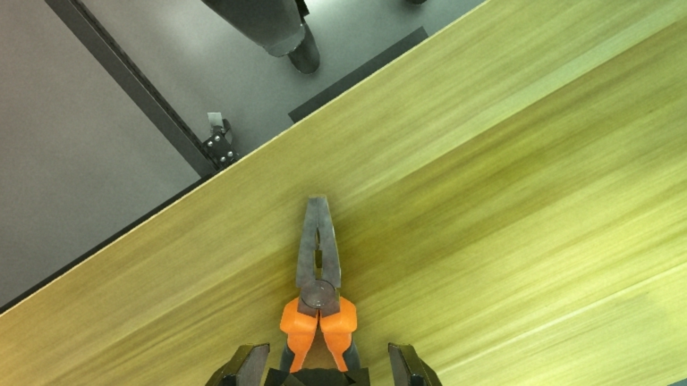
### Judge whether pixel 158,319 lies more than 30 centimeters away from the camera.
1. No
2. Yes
1

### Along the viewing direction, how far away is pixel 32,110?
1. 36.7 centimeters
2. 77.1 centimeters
2

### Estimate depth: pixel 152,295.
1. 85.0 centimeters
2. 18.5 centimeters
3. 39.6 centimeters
2

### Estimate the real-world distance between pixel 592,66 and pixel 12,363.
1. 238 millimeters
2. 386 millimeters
2

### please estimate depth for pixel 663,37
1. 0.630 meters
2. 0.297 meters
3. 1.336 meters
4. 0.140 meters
4

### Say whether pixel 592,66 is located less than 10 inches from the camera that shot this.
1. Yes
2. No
1

